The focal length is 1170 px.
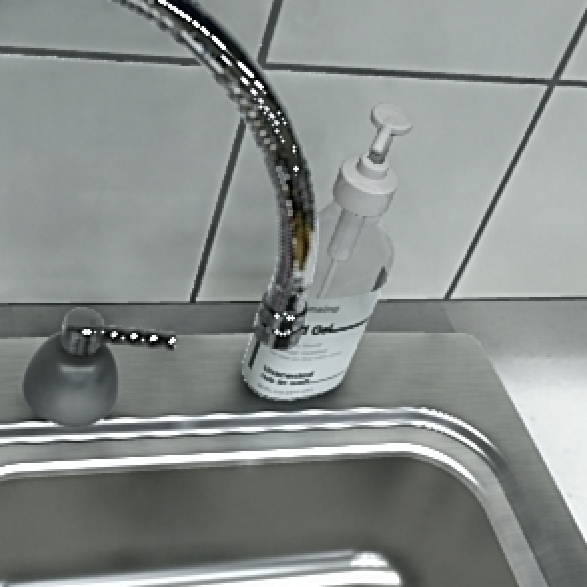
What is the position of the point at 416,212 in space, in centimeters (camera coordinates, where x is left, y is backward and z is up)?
(-8.5, -82.0, 5.6)

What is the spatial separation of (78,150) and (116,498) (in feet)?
0.722

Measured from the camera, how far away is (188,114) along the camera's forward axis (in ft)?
2.309

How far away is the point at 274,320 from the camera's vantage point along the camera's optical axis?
0.523 m

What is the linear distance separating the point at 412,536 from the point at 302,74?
34.1cm

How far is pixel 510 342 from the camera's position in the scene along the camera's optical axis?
0.888 meters

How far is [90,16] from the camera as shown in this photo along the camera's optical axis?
0.637 m

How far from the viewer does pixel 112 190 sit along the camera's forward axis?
730 mm

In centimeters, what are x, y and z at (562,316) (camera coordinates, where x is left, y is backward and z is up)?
(-21.0, -92.7, -1.8)

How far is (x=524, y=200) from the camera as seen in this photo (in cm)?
84.2

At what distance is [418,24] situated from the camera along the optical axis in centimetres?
70.4

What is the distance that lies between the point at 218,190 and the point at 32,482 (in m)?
0.219

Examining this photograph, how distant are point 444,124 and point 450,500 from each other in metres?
0.254

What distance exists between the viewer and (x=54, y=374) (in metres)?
0.696
